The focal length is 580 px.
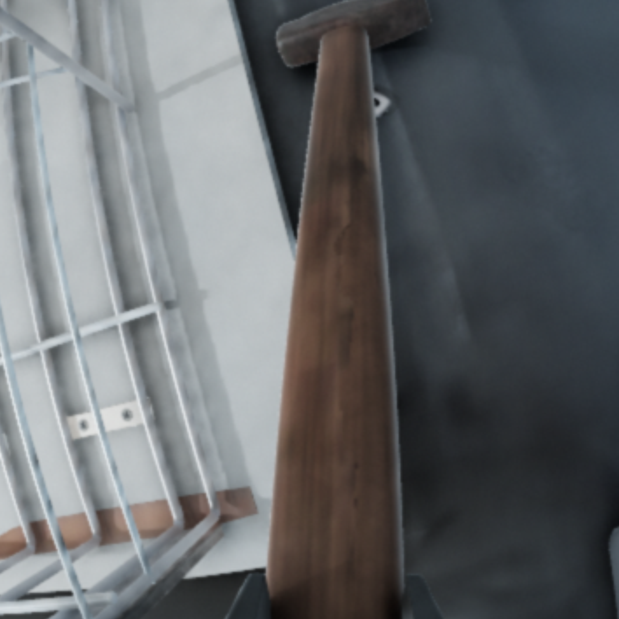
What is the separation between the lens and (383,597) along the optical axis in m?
0.109

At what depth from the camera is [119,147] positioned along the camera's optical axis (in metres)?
0.285

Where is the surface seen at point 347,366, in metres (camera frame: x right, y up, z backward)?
(0.009, -0.014, -0.142)

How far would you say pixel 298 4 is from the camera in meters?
0.288

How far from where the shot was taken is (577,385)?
0.255 metres

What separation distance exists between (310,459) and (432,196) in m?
0.176

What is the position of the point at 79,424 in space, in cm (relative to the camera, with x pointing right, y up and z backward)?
(-12.0, -5.8, -28.2)

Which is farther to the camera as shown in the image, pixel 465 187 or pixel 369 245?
pixel 465 187

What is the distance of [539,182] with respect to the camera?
26.2cm

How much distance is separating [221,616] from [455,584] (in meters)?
0.129

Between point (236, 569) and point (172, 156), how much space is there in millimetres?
208

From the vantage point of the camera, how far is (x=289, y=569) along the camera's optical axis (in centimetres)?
11.7

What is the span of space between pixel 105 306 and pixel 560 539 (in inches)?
10.14

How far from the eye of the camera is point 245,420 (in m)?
0.268

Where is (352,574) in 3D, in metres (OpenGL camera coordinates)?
(0.008, -0.055, -0.112)

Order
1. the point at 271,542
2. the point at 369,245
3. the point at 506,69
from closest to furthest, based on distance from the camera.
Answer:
the point at 271,542 < the point at 369,245 < the point at 506,69

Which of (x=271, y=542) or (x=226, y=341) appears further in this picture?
(x=226, y=341)

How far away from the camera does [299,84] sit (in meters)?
0.286

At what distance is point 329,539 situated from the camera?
0.386 feet

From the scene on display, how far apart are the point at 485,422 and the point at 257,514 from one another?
118mm

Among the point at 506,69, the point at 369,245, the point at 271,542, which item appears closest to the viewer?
the point at 271,542

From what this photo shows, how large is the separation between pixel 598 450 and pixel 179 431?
20.6 centimetres

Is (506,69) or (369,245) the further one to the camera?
(506,69)
